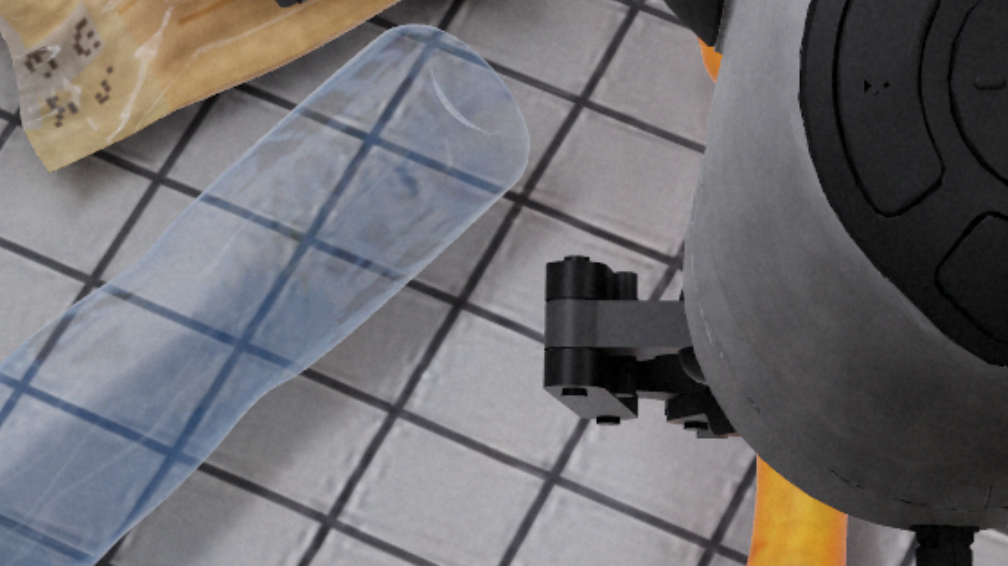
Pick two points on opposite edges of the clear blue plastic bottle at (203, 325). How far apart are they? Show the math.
Real size ≈ 4.9 cm
Edge pixels: (142, 255), (264, 395)
Size in the image = √((264 − 142)² + (395 − 255)²) = 186 px
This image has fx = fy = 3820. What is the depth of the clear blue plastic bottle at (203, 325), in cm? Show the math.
Depth = focal length × real size / size in the image = 3820 × 4.9 / 186 = 100.6 cm
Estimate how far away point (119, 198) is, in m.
1.08
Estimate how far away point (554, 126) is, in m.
1.09
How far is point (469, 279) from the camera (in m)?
1.06
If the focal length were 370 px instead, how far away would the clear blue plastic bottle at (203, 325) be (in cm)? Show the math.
Depth = focal length × real size / size in the image = 370 × 4.9 / 186 = 9.7 cm
